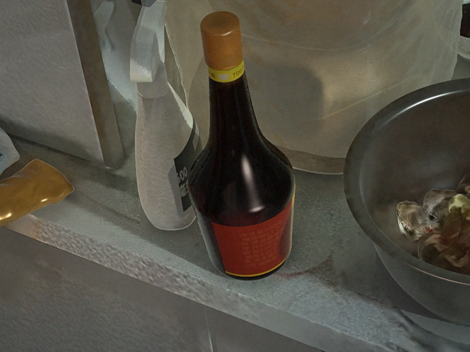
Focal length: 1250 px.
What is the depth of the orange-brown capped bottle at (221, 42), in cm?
103.4
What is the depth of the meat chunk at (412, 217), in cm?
114.0
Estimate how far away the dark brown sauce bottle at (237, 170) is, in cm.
110.4
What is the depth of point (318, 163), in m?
1.22
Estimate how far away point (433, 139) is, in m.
1.18
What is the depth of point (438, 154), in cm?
118.7
